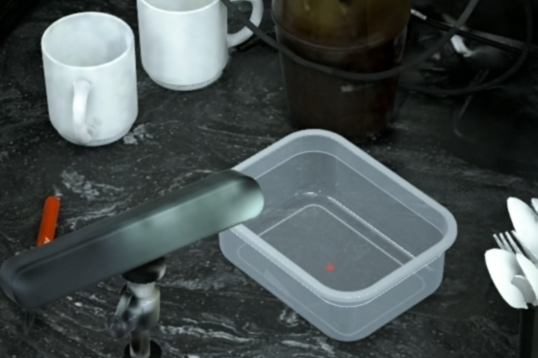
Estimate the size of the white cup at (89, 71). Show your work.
Actual span: about 11.4 cm
Edges: (86, 12), (93, 146)
Span in pixels = sqrt((93 - 86)^2 + (146 - 12)^2) = 134 px
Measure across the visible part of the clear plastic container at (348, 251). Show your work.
Actual span: about 18.8 cm
Edges: (234, 166), (424, 298)
Span in pixels = sqrt((424 - 234)^2 + (298 - 166)^2) = 231 px
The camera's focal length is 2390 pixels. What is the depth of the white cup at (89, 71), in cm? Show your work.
Depth = focal length * actual span / span in pixels = 2390 * 11.4 / 134 = 203.3 cm
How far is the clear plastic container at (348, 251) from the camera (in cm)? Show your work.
Depth = focal length * actual span / span in pixels = 2390 * 18.8 / 231 = 194.5 cm
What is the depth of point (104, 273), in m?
1.515
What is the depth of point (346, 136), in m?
2.031
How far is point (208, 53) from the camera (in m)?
2.075
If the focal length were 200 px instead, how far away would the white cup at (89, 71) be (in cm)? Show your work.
Depth = focal length * actual span / span in pixels = 200 * 11.4 / 134 = 17.0 cm
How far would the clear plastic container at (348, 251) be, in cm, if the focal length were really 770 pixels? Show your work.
Depth = focal length * actual span / span in pixels = 770 * 18.8 / 231 = 62.7 cm
